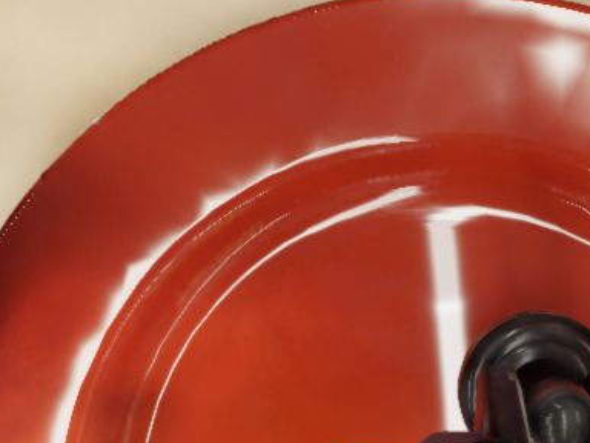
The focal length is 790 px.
(1) Distance of pixel column 163, row 131 from the lens?
Solution: 7.8 inches
(2) What distance is pixel column 481, row 116 from the camera at?
Solution: 7.6 inches
(3) How far are pixel column 278, row 149 and pixel column 235, row 222 from each other?
Solution: 0.8 inches
(4) If I drew a straight line from pixel column 31, row 206 to pixel column 401, row 182, how long would it be?
Solution: 3.5 inches
(5) What is the depth value of pixel column 235, row 222?
Solution: 8.0 inches
(6) What's the distance between pixel column 352, row 314 and pixel column 481, row 116?
Solution: 2.4 inches
(7) Pixel column 352, row 314: less than 5 inches from camera? True or false?
Solution: False
(8) Give me the depth of pixel column 401, row 182.
Solution: 8.0 inches
